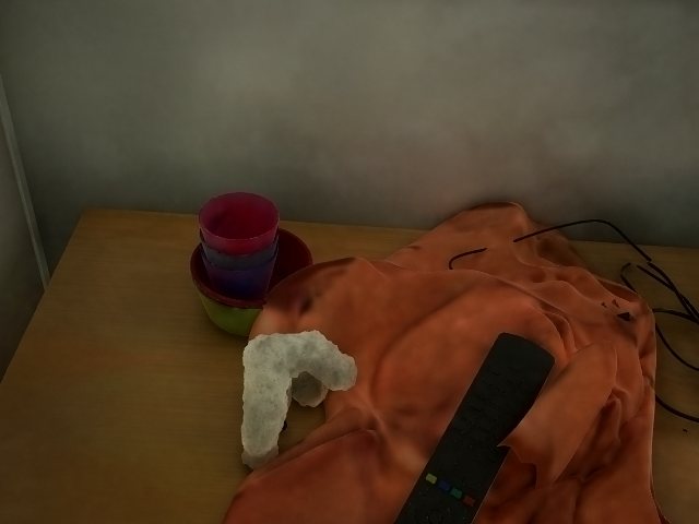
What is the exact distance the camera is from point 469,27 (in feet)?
2.440

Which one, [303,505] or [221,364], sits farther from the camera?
[221,364]

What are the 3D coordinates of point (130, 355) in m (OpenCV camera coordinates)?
(-0.208, 0.089, 0.709)

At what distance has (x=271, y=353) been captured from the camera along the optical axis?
615mm

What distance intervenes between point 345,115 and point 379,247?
15.4 cm

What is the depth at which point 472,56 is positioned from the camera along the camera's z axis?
764 millimetres

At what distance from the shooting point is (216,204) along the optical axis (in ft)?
2.370

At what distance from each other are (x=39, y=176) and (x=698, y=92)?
736 millimetres

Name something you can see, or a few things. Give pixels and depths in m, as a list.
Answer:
- grey-blue cup (233, 263): 0.692 m
- black cord (690, 316): 0.761 m
- bowl (218, 312): 0.713 m

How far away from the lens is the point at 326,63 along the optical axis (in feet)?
2.536

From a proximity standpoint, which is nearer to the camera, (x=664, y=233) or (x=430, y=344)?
(x=430, y=344)

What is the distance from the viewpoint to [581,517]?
59.4 cm

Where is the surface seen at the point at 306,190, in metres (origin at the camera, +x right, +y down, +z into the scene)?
(-0.051, -0.084, 0.878)

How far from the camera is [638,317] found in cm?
71.4

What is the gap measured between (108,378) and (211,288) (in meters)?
0.139

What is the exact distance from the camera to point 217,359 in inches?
28.02

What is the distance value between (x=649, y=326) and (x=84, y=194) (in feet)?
2.109

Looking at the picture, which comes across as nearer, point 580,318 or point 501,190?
point 580,318
